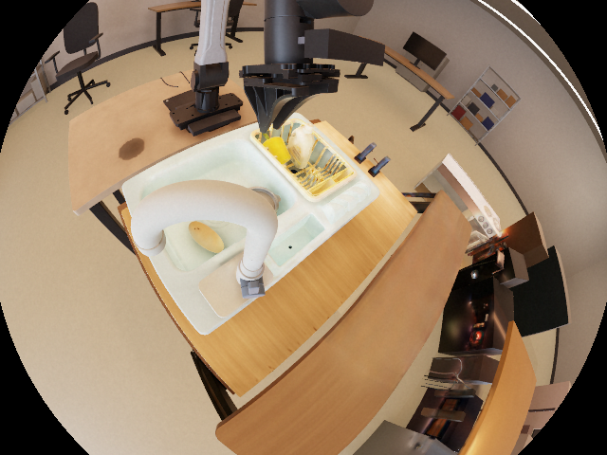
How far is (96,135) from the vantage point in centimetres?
36.6

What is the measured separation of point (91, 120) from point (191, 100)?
1.165ft

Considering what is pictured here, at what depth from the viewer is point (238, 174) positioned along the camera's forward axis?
0.387 meters

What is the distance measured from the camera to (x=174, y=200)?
0.268ft

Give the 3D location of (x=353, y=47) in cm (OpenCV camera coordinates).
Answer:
(4.1, -14.9, 13.2)

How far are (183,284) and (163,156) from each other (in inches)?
13.66

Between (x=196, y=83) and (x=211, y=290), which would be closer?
(x=211, y=290)

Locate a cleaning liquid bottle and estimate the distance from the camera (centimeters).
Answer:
(300, 151), 37.9 centimeters

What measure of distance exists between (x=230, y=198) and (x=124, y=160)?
50.2 centimetres

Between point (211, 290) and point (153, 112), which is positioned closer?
point (211, 290)

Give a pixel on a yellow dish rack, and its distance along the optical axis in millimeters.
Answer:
(320, 188), 396 millimeters

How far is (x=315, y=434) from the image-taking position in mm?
173

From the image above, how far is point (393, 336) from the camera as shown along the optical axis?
261 mm

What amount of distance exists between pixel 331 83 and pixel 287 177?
0.168 m

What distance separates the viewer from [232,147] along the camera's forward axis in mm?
356

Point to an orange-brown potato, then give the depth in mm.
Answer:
(197, 228), 289 mm

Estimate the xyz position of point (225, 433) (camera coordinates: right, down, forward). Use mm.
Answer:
(-86, 228, 148)

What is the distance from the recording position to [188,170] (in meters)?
0.317

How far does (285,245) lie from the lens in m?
0.330

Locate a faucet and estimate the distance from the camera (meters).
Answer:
[229,204], 0.093 meters

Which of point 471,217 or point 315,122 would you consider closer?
point 315,122
